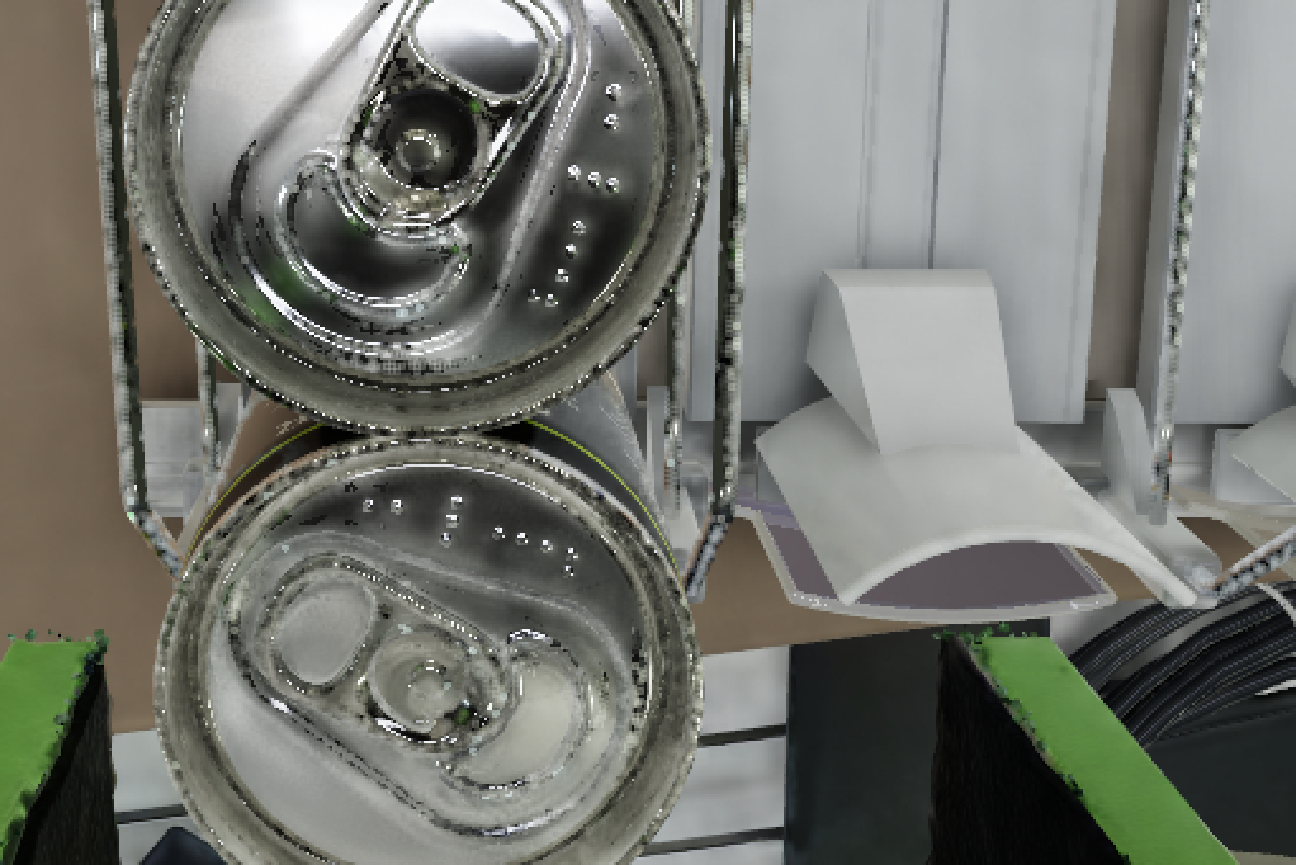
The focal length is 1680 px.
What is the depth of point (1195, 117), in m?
0.243
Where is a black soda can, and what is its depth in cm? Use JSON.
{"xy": [308, 655], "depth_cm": 16.2}
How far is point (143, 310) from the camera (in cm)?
28.1
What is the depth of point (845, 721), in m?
0.444
